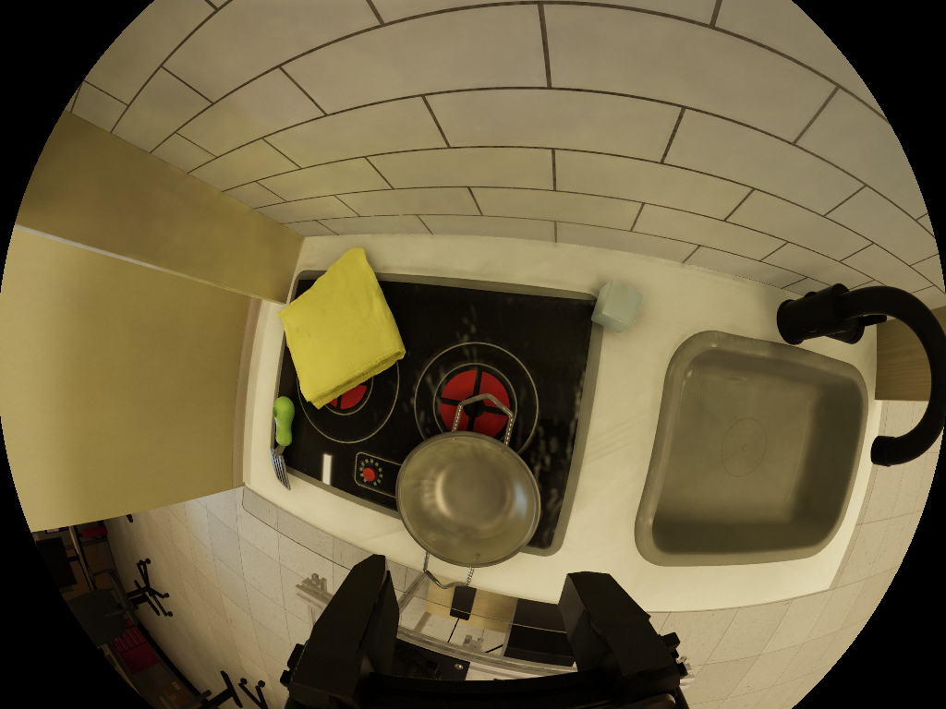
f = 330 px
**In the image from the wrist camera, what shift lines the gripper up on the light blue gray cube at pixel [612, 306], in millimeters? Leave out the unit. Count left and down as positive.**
[-84, -84]

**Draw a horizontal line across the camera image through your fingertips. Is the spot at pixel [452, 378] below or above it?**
above

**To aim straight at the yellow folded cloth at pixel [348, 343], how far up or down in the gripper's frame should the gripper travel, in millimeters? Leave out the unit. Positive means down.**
-52

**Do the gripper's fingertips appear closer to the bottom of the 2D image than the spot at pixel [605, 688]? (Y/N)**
N

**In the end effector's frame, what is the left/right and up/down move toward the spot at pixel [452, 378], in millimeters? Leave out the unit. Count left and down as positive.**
[+18, -29]

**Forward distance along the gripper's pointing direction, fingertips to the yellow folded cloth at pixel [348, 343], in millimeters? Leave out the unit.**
175

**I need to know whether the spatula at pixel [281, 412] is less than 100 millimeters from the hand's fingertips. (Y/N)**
N

